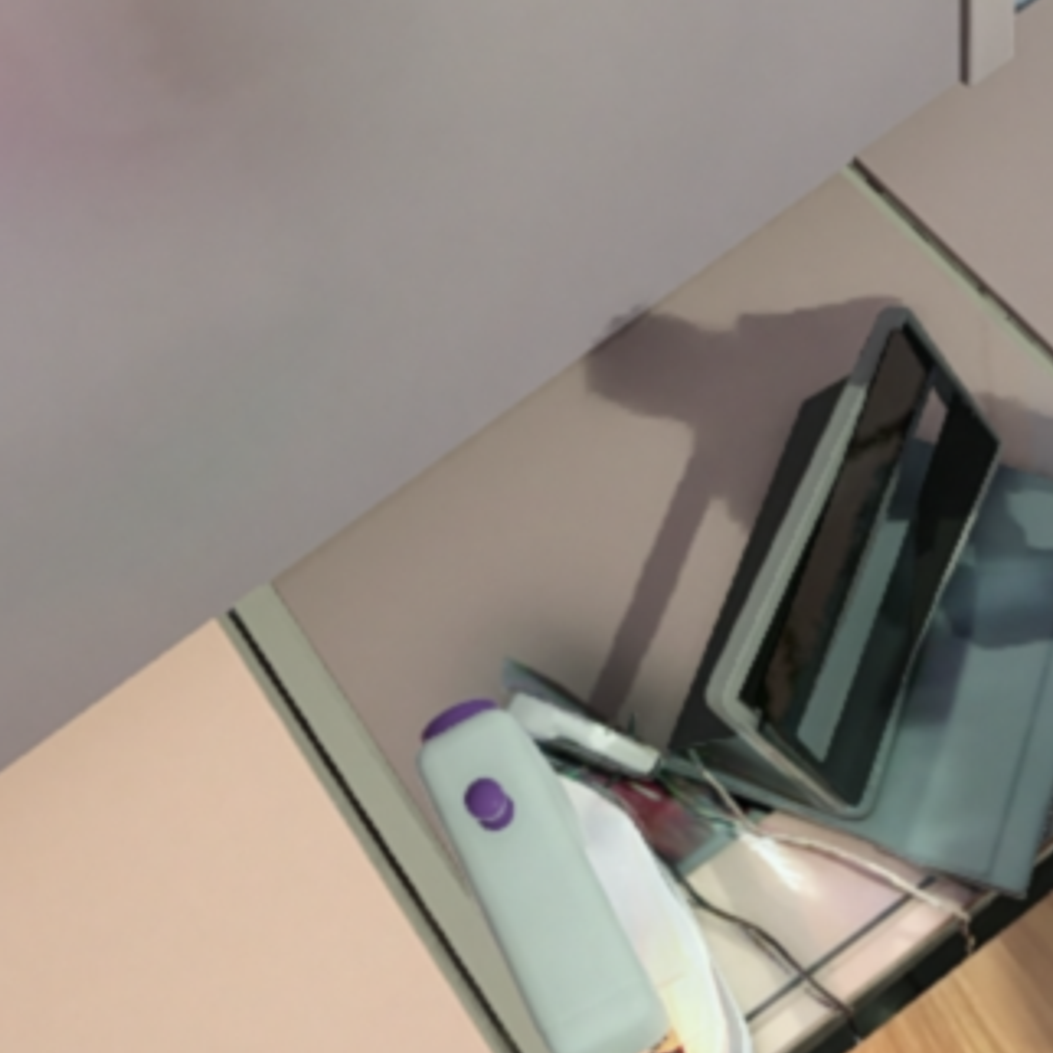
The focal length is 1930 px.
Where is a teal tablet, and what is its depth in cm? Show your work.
Location: (966, 639)
Opposite edges: (842, 829), (997, 435)
Size in pixels = √((997 − 842)² + (829 − 435)²) = 423 px
Real size ≈ 25.0 cm
Distance from the camera = focal length × real size ÷ size in pixels = 1930 × 25.0 ÷ 423 = 114.1 cm
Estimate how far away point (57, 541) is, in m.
1.103
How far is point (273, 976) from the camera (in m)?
1.153
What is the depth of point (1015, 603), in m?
1.136
